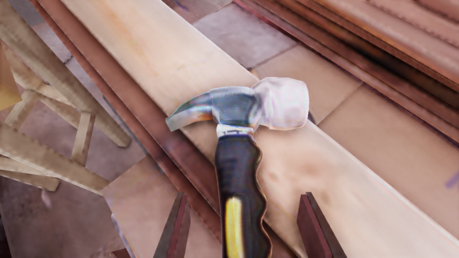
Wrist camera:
Operator: With 0.3 metres more along my pointing direction, would I still be short of the surface at (78, 6)?
Robot: No
Operator: Distance from the end of the fingers to the long dark brown plank at (404, 41), please. Use a full sentence.
Robot: The gap from the gripper tips to the long dark brown plank at (404, 41) is around 0.167 metres.
Operator: I wonder which is closer to the gripper fingertips, the surface at (205, 102) or the surface at (400, 68). Use a full sentence.
Robot: Between the surface at (400, 68) and the surface at (205, 102), the end-of-arm tool is nearest to the surface at (205, 102).
Operator: Where's the surface at (78, 6) relative to the claw, left or right? Use a full sentence.
Robot: In the photo, the surface at (78, 6) is found to the left of the gripper.
